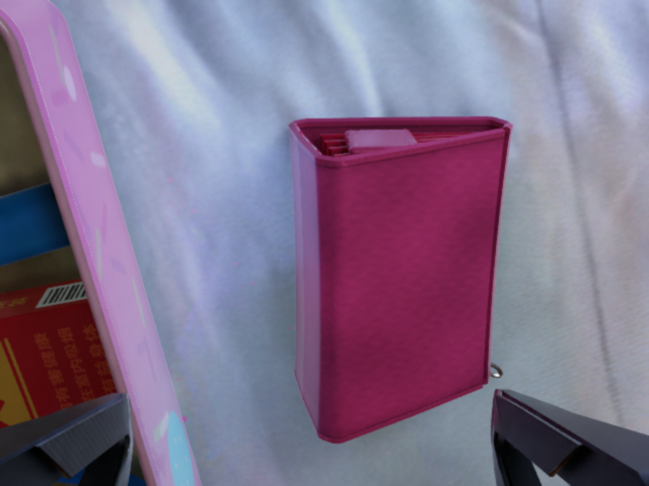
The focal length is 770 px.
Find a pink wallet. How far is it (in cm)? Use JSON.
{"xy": [410, 247], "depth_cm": 23.5}
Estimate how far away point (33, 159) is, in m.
0.25
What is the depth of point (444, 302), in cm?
25.2
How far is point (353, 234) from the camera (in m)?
0.22
